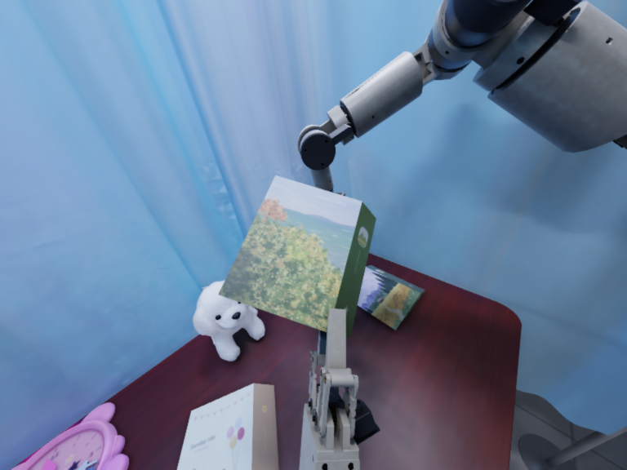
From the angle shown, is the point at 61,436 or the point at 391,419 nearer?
the point at 391,419

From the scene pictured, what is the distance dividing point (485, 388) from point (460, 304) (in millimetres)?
203

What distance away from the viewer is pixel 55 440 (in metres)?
0.37

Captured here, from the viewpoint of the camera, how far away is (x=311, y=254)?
0.821 feet

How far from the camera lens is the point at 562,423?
2.638 ft

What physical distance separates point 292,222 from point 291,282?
82mm

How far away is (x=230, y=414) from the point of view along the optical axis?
0.36 meters

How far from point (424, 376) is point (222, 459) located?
0.40m

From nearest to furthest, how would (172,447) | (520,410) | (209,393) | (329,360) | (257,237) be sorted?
1. (329,360)
2. (257,237)
3. (172,447)
4. (209,393)
5. (520,410)

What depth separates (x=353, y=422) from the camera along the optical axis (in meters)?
0.18

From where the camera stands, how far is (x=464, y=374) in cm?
39.0

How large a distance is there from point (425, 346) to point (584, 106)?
46.8 centimetres

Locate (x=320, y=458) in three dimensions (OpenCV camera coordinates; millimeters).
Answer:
(6, 190, 163)

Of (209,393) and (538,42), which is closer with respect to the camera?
(538,42)

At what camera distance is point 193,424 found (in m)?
0.37

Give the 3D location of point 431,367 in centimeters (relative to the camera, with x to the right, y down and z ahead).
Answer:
(25.1, 28.3, 40.7)

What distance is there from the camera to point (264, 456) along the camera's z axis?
315 mm
